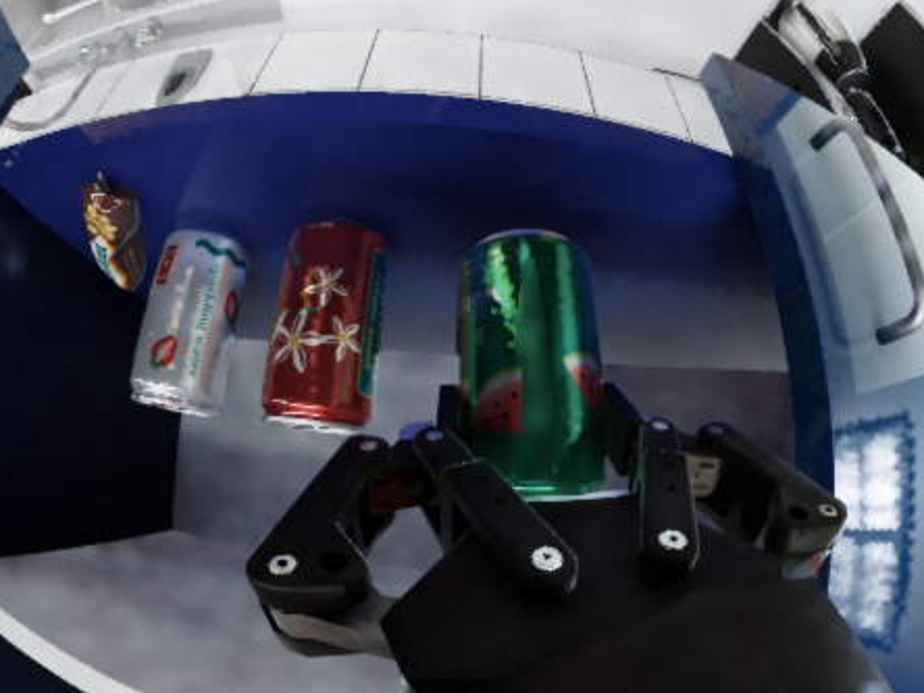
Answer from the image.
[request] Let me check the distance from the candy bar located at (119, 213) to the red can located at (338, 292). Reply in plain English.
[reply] Looks like 13.3 cm.
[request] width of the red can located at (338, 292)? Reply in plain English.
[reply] Best guess: 5.3 cm.
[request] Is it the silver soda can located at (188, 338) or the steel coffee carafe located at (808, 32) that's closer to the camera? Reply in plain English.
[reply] The silver soda can, it seems.
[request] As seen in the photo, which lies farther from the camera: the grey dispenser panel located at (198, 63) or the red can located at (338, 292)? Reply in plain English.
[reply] It would be the grey dispenser panel.
